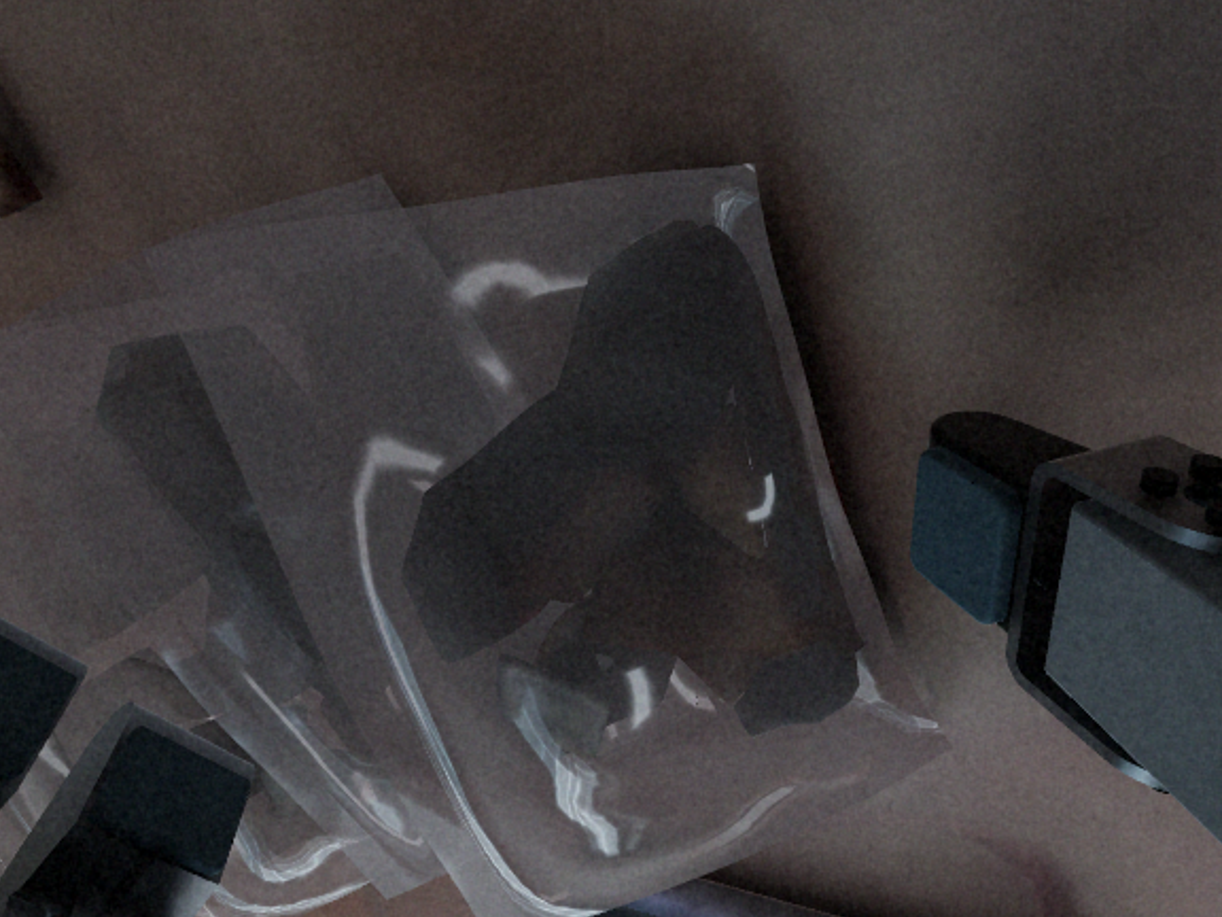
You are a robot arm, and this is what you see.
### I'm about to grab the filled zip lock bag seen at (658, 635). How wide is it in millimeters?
roughly 102 millimeters

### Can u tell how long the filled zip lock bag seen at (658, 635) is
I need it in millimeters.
Approximately 144 millimeters.

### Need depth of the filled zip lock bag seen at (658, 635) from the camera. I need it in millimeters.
Maybe 142 millimeters.

